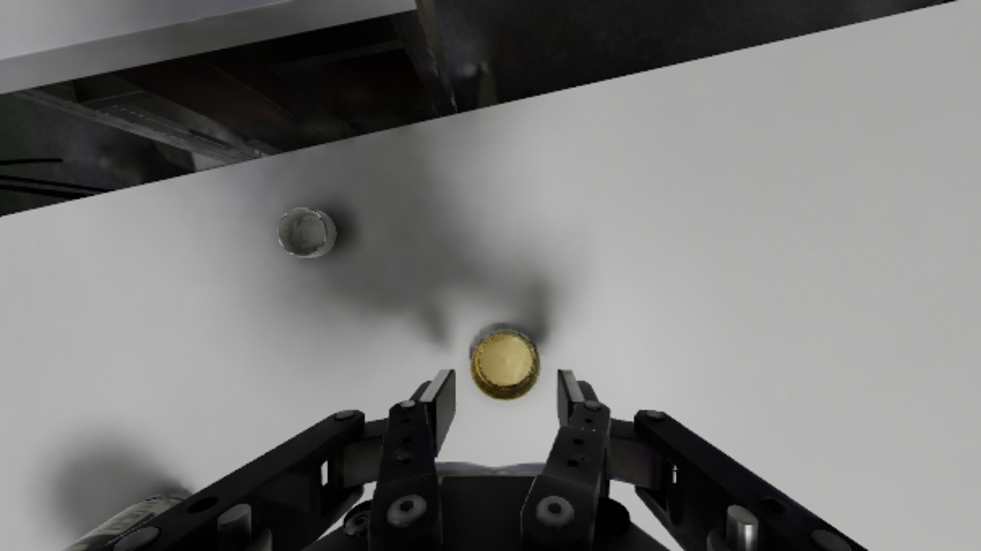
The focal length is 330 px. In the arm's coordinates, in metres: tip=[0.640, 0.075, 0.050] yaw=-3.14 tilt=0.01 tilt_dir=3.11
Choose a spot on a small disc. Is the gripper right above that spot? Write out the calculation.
Small disc: pixel (498, 360)
Where the gripper would land: (507, 362)
Error right in the image ≈ -0.005 m
Error up in the image ≈ 0.001 m
Image right, in the arm's axes = (cos(yaw), sin(yaw)) = (cos(-3.14), sin(-3.14)) = (-1.000, -0.002)
Image up, in the arm's axes = (-sin(yaw), cos(yaw)) = (0.002, -1.000)
Move = error right × image right + error up × image up = -0.005 × (-1.000, -0.002) + 0.001 × (0.002, -1.000) = (0.005, -0.001) m
Goal = tip + move = (0.640, 0.075) + (0.005, -0.001) = (0.645, 0.074) m
Distance to move = √(0.005² + (-0.001)²) = 0.005 m
Lined up (within 0.02 m)? 0.005 < 0.02, so yes
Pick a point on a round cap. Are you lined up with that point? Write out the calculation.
Round cap: pixel (294, 229)
Where the gripper would land: (507, 362)
Error right in the image ≈ -0.125 m
Error up in the image ≈ 0.080 m
Image right, in the arm's axes = (cos(yaw), sin(yaw)) = (cos(-3.14), sin(-3.14)) = (-1.000, -0.002)
Image up, in the arm's axes = (-sin(yaw), cos(yaw)) = (0.002, -1.000)
Move = error right × image right + error up × image up = -0.125 × (-1.000, -0.002) + 0.080 × (0.002, -1.000) = (0.125, -0.080) m
Goal = tip + move = (0.640, 0.075) + (0.125, -0.080) = (0.765, -0.005) m
Distance to move = √(0.125² + (-0.080)²) = 0.148 m
Lined up (within 0.02 m)? 0.148 ≥ 0.02, so no
